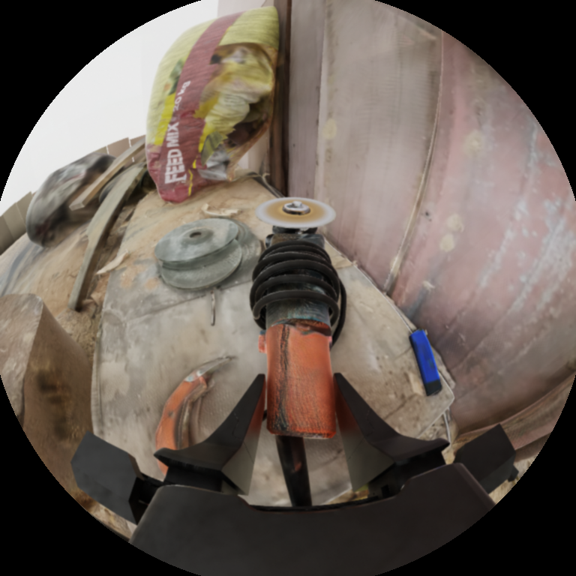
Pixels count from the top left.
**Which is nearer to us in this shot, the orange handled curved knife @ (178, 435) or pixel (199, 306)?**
the orange handled curved knife @ (178, 435)

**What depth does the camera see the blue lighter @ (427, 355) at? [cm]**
~17.7 cm

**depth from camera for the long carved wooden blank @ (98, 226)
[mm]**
~380 mm

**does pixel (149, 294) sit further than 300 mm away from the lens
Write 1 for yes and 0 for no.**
0

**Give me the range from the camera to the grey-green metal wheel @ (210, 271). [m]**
~0.254 m

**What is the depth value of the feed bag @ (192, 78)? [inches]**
~9.7 in

